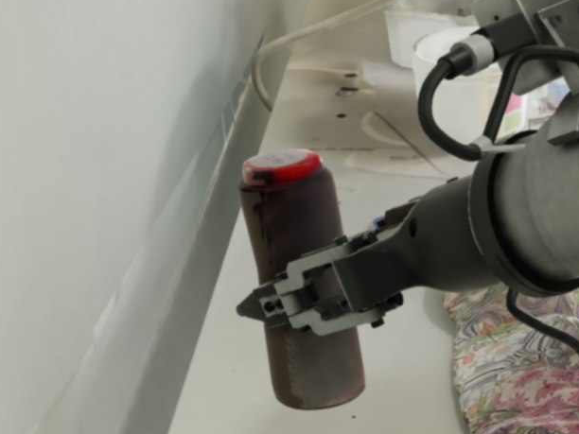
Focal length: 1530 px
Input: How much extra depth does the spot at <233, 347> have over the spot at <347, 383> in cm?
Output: approx. 23.7 centimetres
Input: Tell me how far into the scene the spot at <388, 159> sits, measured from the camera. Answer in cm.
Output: approx. 124.5 centimetres
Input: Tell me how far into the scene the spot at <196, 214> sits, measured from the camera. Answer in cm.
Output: approx. 136.2 centimetres
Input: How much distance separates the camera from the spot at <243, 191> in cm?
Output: approx. 74.2 centimetres
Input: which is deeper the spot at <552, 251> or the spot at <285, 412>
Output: the spot at <285, 412>
